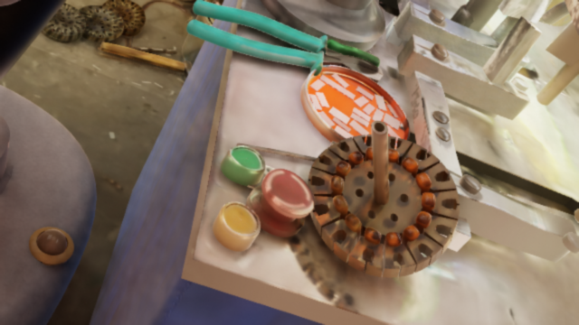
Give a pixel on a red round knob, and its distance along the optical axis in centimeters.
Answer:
[287, 205], 47.2 centimeters

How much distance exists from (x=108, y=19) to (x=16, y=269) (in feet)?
3.188

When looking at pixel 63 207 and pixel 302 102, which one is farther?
pixel 63 207

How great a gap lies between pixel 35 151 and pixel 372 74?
2.081 ft

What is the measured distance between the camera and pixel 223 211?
0.461m

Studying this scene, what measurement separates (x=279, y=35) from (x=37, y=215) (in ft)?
1.787

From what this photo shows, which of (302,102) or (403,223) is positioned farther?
(302,102)

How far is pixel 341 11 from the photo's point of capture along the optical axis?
0.689 metres

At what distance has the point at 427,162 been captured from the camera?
1.737 feet

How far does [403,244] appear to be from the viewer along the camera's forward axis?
489 mm

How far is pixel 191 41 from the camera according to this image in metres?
1.822

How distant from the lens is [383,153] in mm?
460

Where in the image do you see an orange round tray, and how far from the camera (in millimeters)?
(341, 101), 629 millimeters

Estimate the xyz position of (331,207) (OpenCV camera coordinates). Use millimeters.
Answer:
(31, 33, 509)

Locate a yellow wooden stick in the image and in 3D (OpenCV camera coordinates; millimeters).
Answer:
[155,59], at (-342, -264, 1760)

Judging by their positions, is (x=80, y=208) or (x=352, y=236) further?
(x=80, y=208)

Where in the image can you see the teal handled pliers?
[231,41]

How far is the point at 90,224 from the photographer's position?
1.087m

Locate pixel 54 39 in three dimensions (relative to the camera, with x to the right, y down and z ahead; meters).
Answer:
(-0.567, -0.298, 1.667)

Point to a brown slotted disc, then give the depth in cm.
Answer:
[365, 205], 51.1 cm

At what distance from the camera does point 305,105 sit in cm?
60.0

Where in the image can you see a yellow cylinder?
[231,224]

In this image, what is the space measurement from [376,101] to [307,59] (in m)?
0.078
